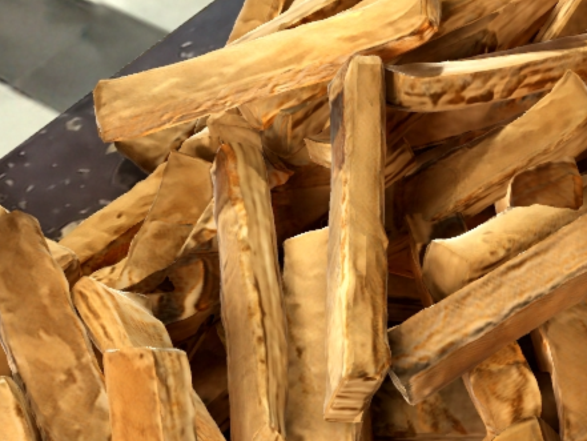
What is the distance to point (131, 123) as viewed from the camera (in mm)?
1556

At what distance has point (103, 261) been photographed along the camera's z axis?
1.665 meters

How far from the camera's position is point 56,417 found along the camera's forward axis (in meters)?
1.463

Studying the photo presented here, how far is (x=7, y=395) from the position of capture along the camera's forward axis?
147.0cm

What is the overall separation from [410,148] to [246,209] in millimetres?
103

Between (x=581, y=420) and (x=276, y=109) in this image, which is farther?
(x=276, y=109)

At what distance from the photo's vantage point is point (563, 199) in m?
1.504

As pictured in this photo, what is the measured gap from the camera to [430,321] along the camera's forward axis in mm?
1446

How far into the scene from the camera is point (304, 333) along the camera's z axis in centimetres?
147.6

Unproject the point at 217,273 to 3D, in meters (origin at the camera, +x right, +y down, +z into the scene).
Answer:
(-0.037, 0.026, 1.545)

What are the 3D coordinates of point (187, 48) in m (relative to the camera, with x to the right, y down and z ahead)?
(-0.061, -0.099, 1.810)

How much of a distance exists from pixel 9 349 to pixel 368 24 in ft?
0.778

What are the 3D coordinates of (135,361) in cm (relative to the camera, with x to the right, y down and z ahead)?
(-7.1, 6.3, 141.0)

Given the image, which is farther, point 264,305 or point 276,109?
point 276,109

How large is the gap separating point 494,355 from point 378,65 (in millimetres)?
152

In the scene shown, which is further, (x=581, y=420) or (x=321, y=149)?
(x=321, y=149)

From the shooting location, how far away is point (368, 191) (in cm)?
147.7

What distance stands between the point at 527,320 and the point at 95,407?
205 millimetres

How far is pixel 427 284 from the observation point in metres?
1.494

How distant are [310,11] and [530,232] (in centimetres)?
20.3

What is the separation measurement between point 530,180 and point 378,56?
0.323 ft
